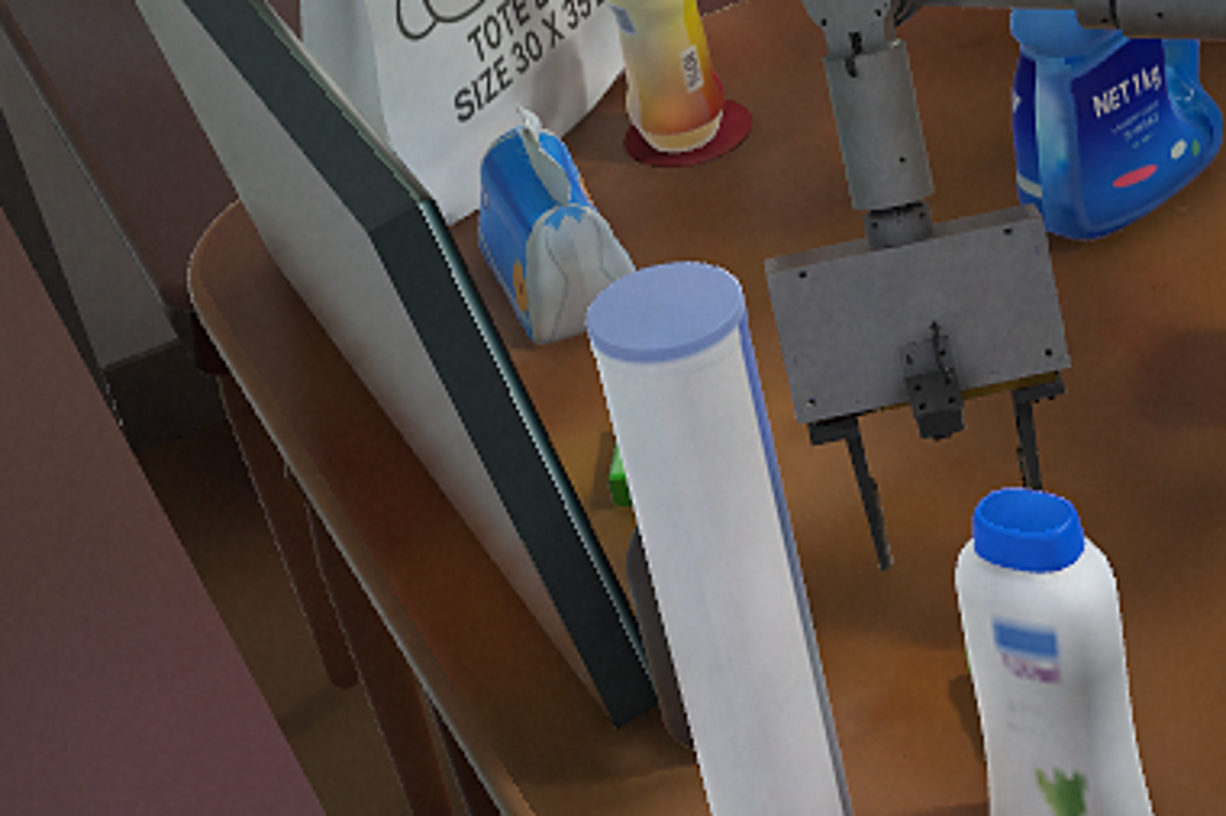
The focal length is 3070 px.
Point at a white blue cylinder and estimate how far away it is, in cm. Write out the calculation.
Location: (769, 769)
Edges: (684, 698), (819, 664)
Span in the image = √((819 - 684)² + (698 - 664)²) = 139 px
Real span ≈ 6.4 cm
Distance from the camera = focal length × real span / span in the image = 3070 × 6.4 / 139 = 141.4 cm
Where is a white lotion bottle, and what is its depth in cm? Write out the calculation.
Location: (1037, 717)
Edges: (981, 710), (1128, 688)
Span in the image = √((1128 - 981)² + (710 - 688)²) = 149 px
Real span ≈ 7.5 cm
Distance from the camera = focal length × real span / span in the image = 3070 × 7.5 / 149 = 154.5 cm
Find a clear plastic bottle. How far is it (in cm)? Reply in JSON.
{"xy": [679, 111], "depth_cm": 215.3}
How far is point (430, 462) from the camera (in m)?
1.875
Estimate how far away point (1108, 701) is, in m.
1.495
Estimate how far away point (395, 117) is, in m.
2.084
